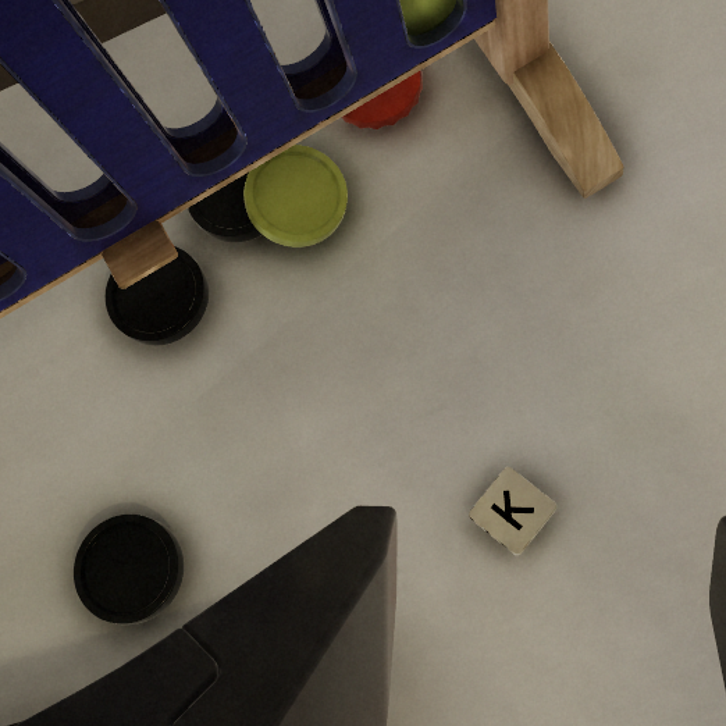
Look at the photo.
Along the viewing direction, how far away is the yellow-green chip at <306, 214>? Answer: Approximately 358 mm.
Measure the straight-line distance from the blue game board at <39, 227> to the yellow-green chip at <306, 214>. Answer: Best guess: 92 mm.
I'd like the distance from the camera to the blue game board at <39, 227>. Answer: 294 mm or so.
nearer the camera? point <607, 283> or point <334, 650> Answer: Point <334, 650> is in front.
